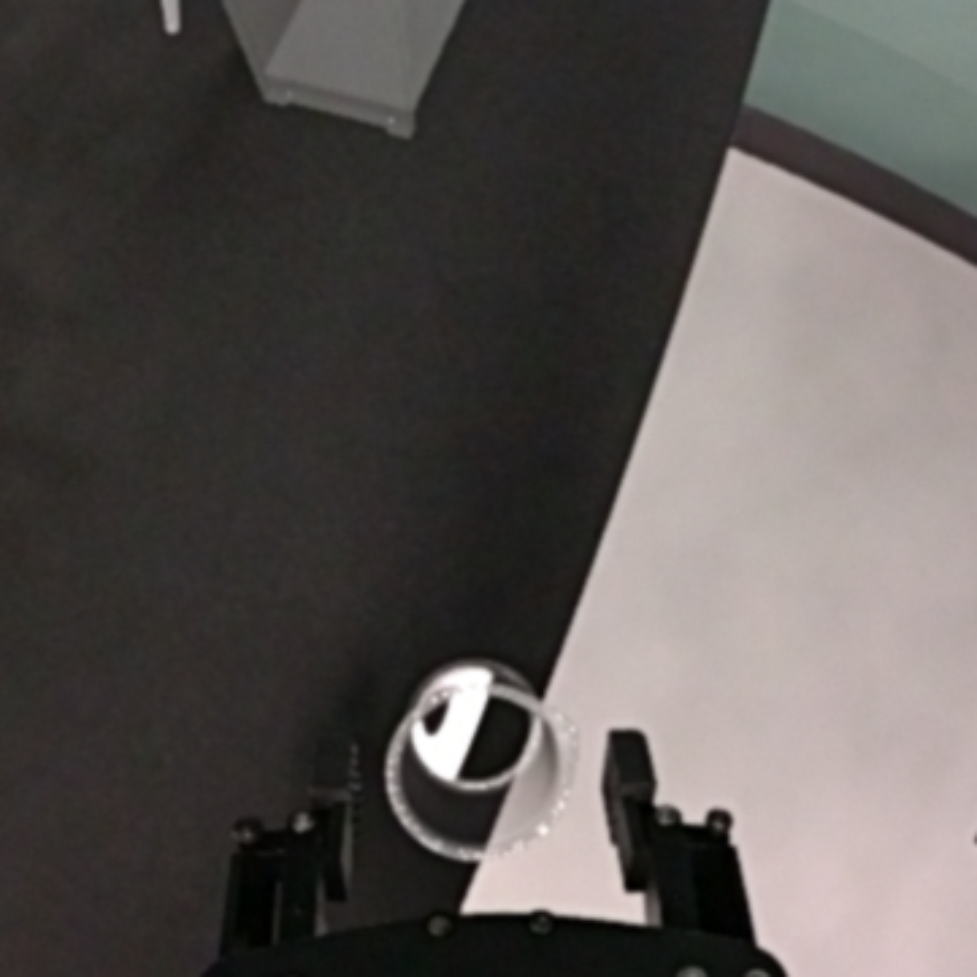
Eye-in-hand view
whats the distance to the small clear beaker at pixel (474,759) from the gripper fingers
4.2cm
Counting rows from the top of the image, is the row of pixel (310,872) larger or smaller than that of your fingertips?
larger
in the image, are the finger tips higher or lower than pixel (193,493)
lower
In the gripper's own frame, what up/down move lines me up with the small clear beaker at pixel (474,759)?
down: 2.5cm
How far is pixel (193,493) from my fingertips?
10.7cm
